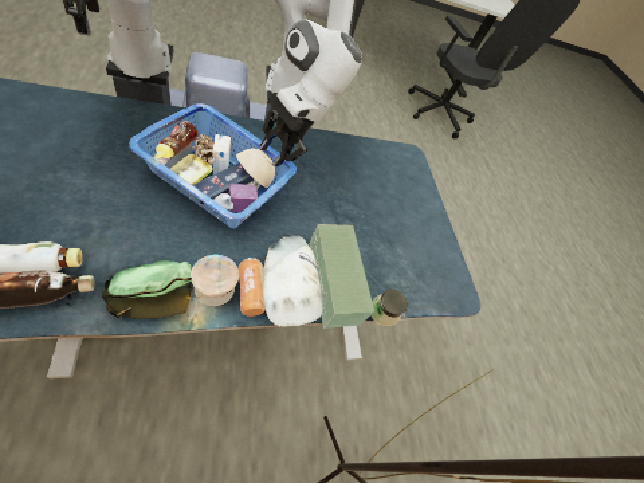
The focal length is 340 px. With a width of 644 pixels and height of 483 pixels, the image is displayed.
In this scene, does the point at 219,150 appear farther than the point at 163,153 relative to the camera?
Yes

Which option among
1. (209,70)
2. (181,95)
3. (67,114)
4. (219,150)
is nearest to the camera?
(219,150)

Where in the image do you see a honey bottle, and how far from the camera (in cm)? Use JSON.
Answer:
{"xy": [177, 138], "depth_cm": 86.0}

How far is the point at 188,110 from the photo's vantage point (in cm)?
93.9

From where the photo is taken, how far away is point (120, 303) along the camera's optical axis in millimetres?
715

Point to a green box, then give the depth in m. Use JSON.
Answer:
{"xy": [345, 267], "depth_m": 0.810}

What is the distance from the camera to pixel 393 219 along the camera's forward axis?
107.7 centimetres

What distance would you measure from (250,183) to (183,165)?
0.580 ft

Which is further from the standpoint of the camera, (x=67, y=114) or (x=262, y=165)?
(x=67, y=114)

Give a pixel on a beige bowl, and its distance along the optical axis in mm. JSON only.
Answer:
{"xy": [247, 160], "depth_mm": 865}

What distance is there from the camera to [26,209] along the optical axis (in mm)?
778

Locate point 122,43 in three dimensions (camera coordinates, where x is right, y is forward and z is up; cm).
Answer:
(-58.8, 101.6, 58.6)

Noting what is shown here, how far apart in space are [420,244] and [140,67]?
103.7cm

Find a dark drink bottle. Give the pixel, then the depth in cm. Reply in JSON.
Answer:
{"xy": [18, 283], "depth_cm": 63.2}

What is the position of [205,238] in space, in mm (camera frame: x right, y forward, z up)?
(-291, 861, 8)

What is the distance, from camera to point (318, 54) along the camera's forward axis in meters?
0.715

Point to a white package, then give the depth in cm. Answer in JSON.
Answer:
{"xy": [286, 278], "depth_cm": 81.2}

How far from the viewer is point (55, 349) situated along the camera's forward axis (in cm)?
124.5

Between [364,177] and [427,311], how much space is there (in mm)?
490

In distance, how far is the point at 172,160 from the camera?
89.6 centimetres

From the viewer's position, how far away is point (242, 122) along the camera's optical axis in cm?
112.7

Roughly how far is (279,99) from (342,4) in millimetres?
275
